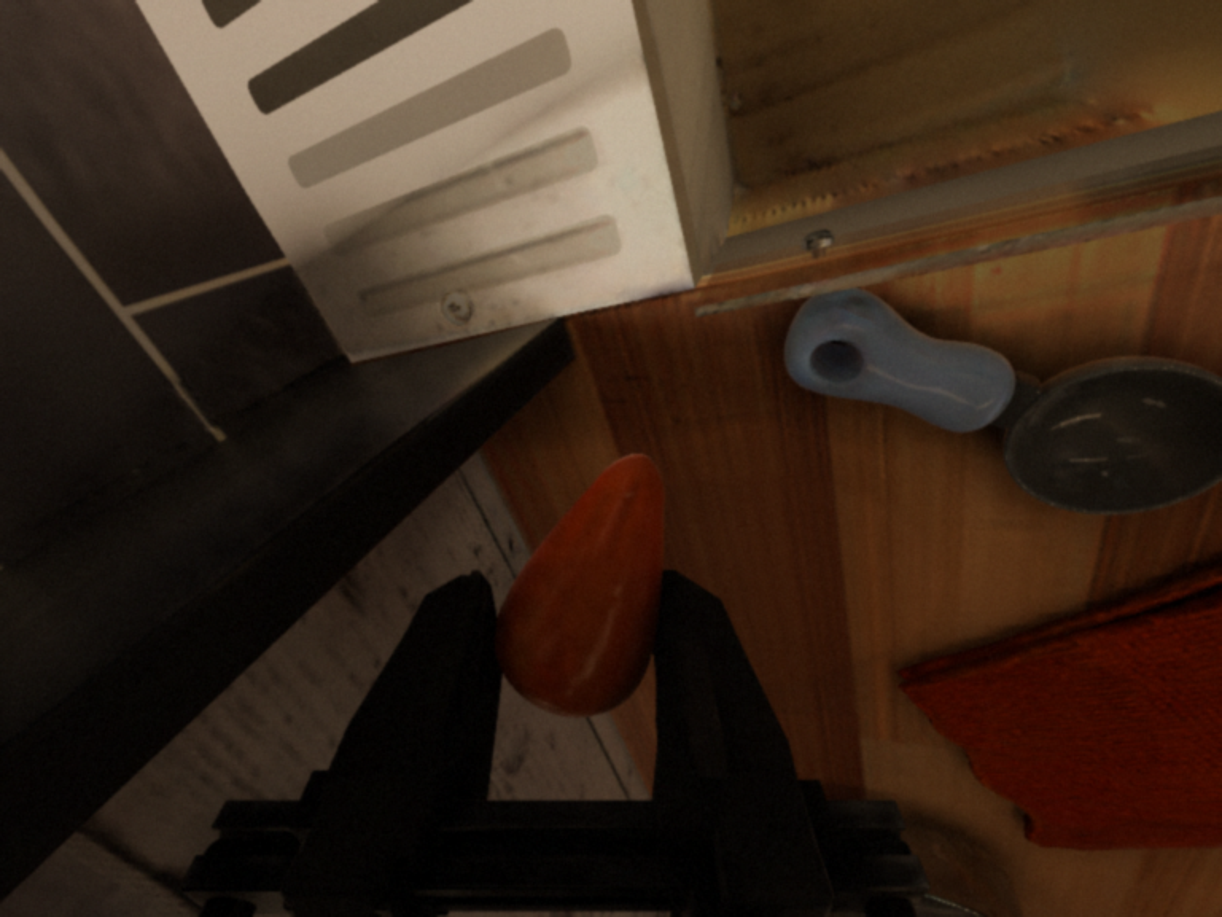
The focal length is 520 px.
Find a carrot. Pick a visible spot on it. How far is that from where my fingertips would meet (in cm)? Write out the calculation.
Where the fingertips would meet: at (577, 617), depth ≈ 10.8 cm
Carrot: at (575, 620), depth ≈ 9.0 cm
Ahead = object depth - fingertip depth = 9.0 - 10.8 = -1.8 cm
Right of the fingertips ≈ 0.1 cm
Down from the fingertips ≈ -0.5 cm
Straight-line distance = √(ahead² + right² + down²) = √((-1.8)² + 0.1² + (-0.5)²) = 1.9 cm
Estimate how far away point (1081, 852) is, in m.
0.20
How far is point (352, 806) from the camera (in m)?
0.07
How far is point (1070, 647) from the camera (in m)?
0.14
